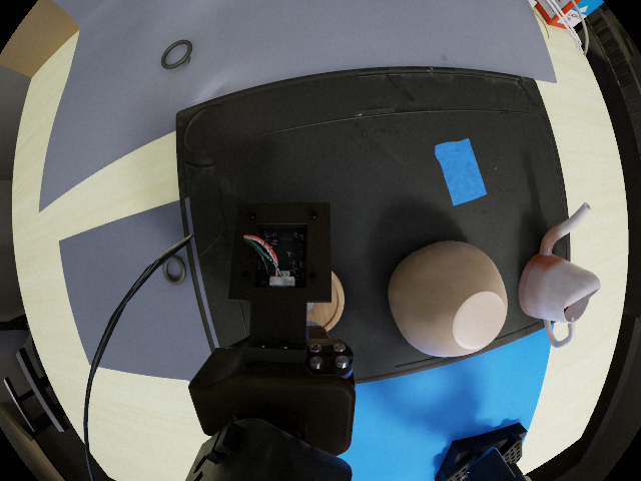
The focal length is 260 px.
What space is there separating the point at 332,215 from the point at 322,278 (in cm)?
8.5

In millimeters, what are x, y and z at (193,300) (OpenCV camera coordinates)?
(-106, 50, 192)

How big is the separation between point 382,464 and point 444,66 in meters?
0.403

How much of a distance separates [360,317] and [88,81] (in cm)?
43.0

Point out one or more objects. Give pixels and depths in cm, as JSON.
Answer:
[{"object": "beige rounded container", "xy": [438, 303], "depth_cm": 12.5}, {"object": "dark ring", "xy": [169, 49], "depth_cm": 18.0}]

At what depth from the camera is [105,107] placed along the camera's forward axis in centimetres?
19.0

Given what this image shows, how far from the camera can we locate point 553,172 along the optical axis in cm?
16.9

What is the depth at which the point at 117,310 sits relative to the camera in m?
0.079

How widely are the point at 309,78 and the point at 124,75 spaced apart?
223 millimetres

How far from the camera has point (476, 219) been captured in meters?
0.177

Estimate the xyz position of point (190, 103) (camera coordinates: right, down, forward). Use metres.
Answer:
(-0.116, -0.122, 0.185)

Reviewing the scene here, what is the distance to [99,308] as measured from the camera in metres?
0.203

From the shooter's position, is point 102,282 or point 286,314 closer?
point 286,314

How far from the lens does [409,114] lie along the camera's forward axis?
0.574 ft

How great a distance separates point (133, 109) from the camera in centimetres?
18.8

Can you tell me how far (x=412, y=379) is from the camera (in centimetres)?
19.0

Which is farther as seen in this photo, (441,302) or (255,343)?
(441,302)

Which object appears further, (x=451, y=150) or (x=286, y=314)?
(x=451, y=150)
